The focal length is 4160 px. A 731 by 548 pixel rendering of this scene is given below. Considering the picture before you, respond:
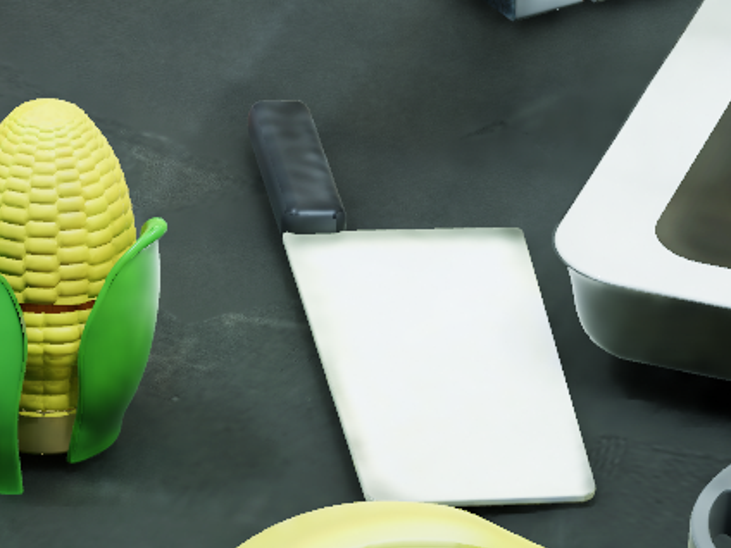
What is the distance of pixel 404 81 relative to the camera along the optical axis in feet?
3.422

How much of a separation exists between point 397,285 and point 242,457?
73mm

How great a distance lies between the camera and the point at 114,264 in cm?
86.6

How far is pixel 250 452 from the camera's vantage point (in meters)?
0.898

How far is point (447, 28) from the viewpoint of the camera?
42.06 inches

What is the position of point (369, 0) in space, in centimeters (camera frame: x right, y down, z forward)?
(0.1, -7.1, 108.1)

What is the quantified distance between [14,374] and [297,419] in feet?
0.239

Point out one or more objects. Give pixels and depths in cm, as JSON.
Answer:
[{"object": "white cleaver", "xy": [400, 326], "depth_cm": 93.4}]

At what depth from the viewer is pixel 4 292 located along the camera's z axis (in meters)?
0.862

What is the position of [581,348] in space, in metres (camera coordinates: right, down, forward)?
(0.049, 0.017, 0.937)

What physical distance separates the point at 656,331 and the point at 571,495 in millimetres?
46

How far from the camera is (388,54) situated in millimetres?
1056

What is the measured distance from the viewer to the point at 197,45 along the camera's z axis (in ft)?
3.469

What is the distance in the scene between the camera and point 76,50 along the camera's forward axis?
3.457ft

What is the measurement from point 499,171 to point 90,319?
0.168 metres
